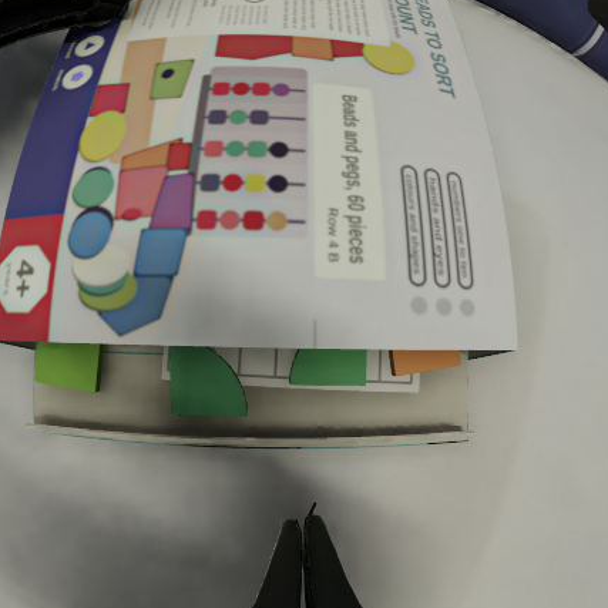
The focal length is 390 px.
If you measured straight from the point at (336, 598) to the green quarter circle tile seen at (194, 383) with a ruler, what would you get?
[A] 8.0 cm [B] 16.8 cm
A
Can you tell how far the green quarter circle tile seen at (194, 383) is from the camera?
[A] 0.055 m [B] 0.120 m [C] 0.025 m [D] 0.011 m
B
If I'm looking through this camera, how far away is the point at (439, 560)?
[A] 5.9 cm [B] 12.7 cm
B
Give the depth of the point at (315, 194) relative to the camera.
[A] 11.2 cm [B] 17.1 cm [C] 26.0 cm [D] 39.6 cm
A
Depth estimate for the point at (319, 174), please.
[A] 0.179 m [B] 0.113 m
B
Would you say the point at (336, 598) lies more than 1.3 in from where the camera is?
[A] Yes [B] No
A
